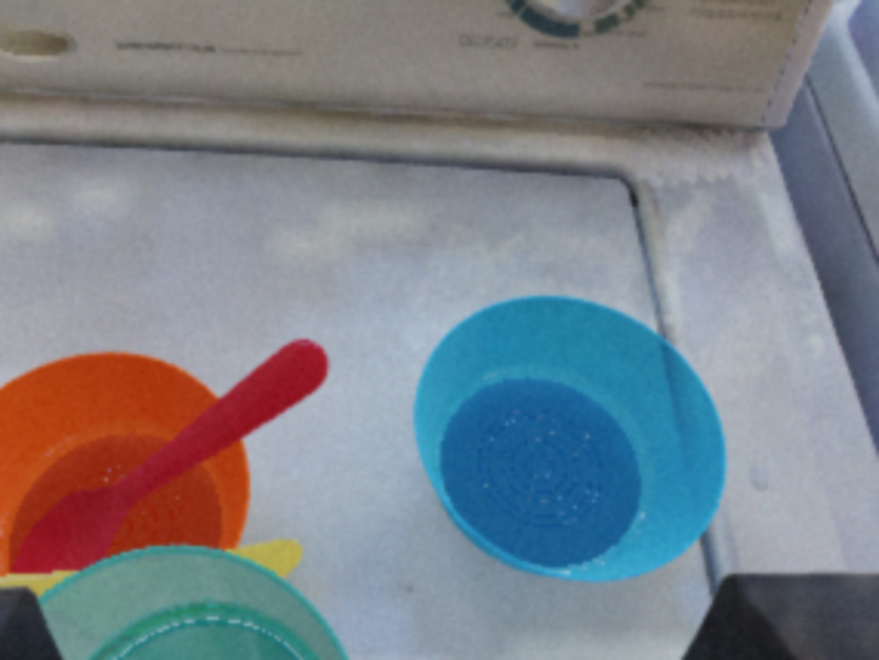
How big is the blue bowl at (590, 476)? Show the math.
Physical size ≈ 12.0 cm
Edges: (416, 439), (724, 439)
Size in the image = 724 - 416 = 308 px
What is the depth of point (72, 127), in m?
0.418
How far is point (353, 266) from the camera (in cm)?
37.8
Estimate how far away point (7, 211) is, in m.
0.391
